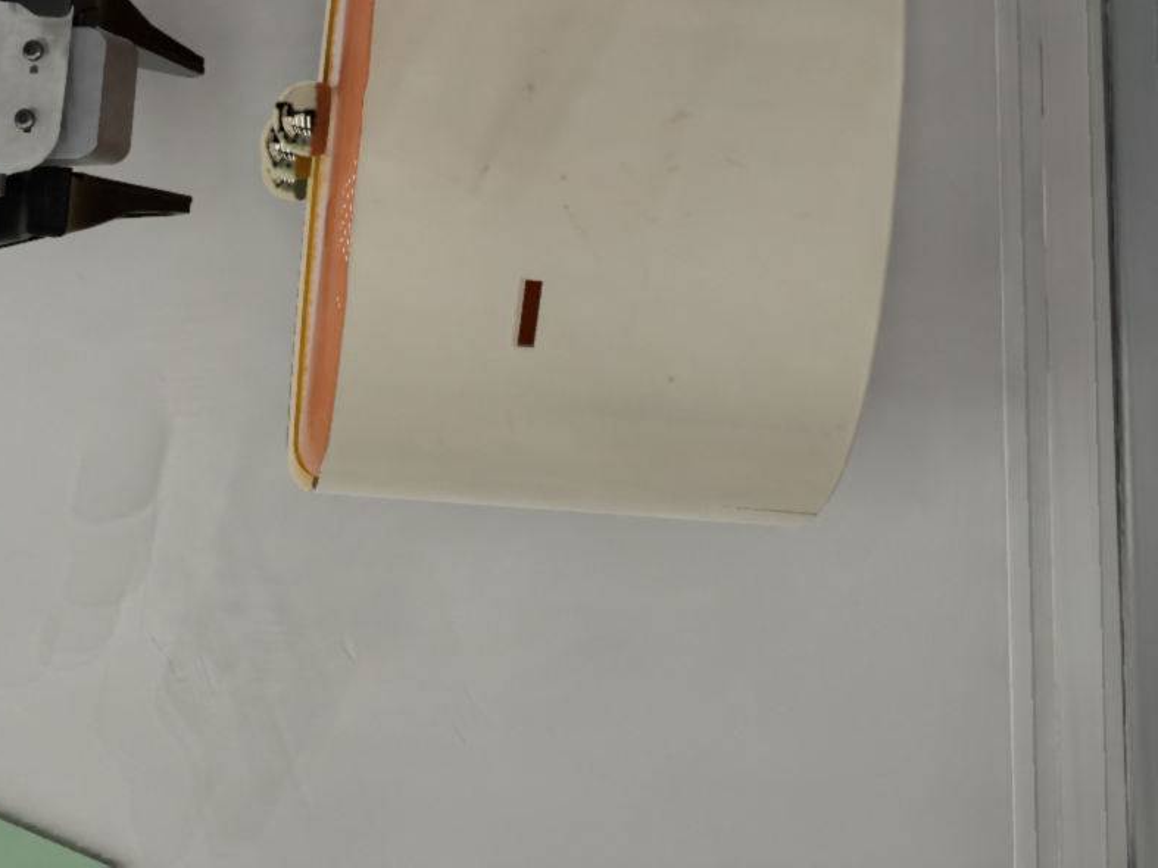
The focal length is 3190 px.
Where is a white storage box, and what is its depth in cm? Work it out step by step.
Position in the image: (696, 12)
Edge pixels: (260, 138), (895, 196)
Size in pixels = √((895 − 260)² + (196 − 138)²) = 638 px
Physical size ≈ 19.8 cm
Depth = focal length × physical size / size in pixels = 3190 × 19.8 / 638 = 99.0 cm
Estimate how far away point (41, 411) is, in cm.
120.2
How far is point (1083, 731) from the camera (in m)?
1.215
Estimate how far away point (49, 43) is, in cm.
90.4
